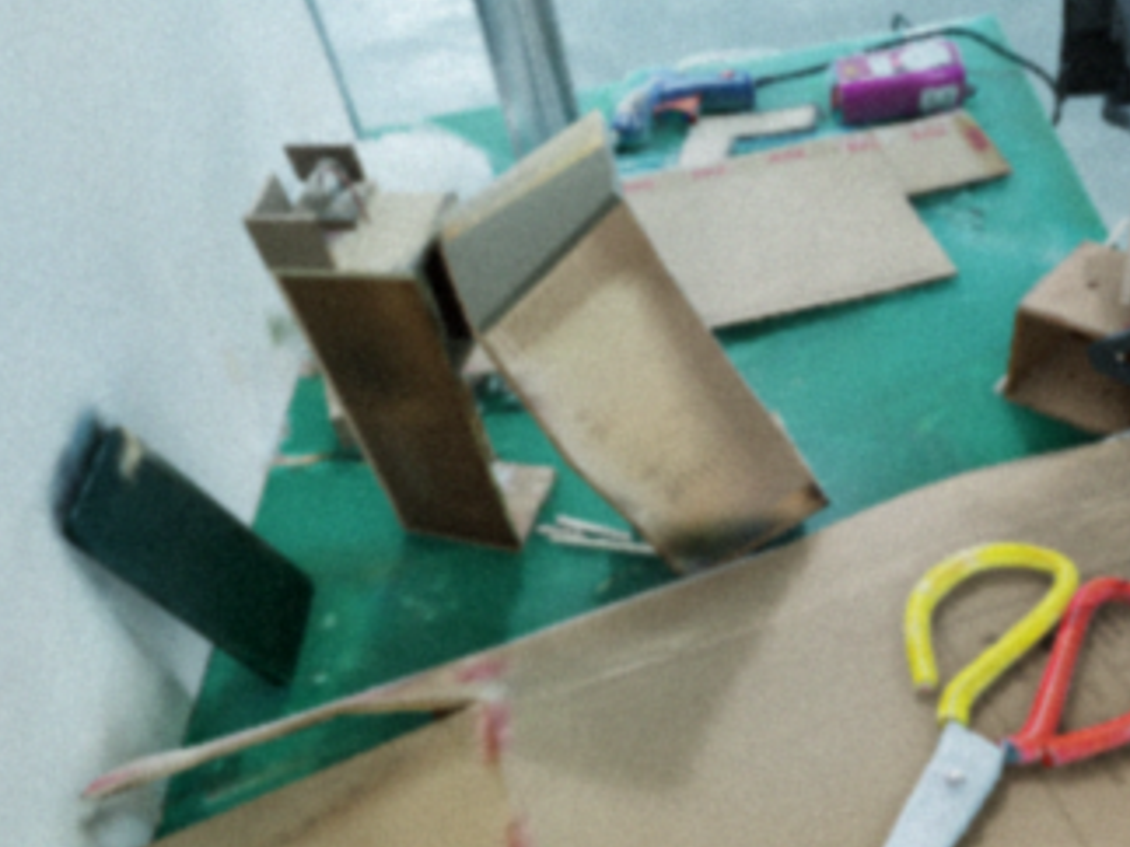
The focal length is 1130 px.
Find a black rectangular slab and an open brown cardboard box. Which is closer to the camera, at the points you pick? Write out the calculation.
Black rectangular slab: at (127, 519), depth ≈ 56.9 cm
Open brown cardboard box: at (613, 320), depth ≈ 49.9 cm
Comparison: 49.9 < 56.9
Closer to the camera: open brown cardboard box
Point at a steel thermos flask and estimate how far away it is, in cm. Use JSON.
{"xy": [526, 1], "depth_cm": 87.2}
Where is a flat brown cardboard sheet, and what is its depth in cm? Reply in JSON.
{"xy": [743, 232], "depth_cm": 82.4}
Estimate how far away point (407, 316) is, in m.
0.548
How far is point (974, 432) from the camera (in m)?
0.668
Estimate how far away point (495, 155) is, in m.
1.002
